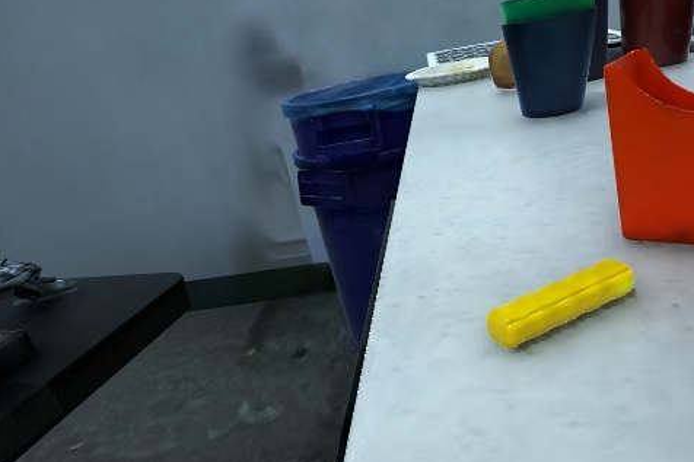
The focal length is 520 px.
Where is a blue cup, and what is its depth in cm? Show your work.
Location: (564, 59)
Opposite edges: (549, 17), (567, 113)
Span in pixels = sqrt((567 - 549)**2 + (113 - 17)**2) = 98 px
Physical span ~ 8.0 cm
Depth = focal length * physical span / span in pixels = 520 * 8.0 / 98 = 42.4 cm
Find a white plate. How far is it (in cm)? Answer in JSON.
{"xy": [427, 79], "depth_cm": 83.8}
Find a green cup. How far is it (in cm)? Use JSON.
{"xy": [563, 2], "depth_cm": 40.8}
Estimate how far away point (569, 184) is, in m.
0.29
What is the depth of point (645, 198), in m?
0.20
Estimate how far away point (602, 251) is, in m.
0.21
